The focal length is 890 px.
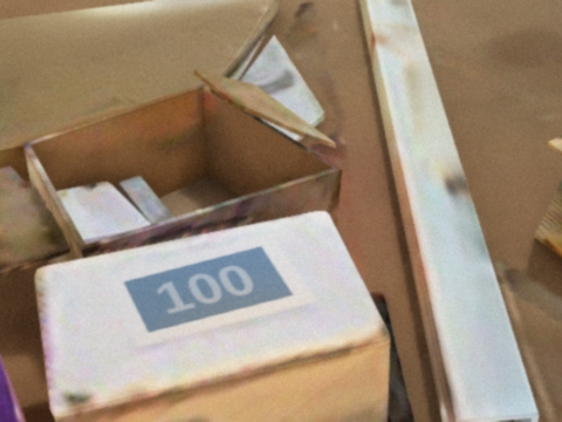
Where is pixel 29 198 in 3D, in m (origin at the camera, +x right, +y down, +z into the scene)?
(-0.127, -0.006, 0.458)

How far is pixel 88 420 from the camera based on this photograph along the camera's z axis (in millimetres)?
327

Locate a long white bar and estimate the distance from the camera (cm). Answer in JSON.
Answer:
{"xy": [440, 243], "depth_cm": 48.7}

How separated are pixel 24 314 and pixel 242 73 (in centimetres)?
28.5

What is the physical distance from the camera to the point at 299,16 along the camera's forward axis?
0.773 m

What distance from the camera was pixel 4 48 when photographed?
0.668 metres

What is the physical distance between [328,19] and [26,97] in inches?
10.98

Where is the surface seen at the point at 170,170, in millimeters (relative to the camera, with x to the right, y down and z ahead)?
(-67, -25, 547)

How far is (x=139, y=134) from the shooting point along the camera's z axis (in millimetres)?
514

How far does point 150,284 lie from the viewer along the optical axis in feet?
1.231

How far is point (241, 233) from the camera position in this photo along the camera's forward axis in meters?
0.398

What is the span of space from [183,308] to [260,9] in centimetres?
41.5

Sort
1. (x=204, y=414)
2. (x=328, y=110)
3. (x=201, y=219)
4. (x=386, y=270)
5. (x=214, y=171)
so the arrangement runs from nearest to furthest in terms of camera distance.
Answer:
(x=204, y=414) < (x=201, y=219) < (x=386, y=270) < (x=214, y=171) < (x=328, y=110)

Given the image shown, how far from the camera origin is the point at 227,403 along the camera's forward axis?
0.340 meters

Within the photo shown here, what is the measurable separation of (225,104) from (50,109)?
144mm

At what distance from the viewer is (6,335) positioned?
470 mm

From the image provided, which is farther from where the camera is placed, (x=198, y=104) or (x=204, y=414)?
(x=198, y=104)

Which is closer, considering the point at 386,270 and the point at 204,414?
the point at 204,414
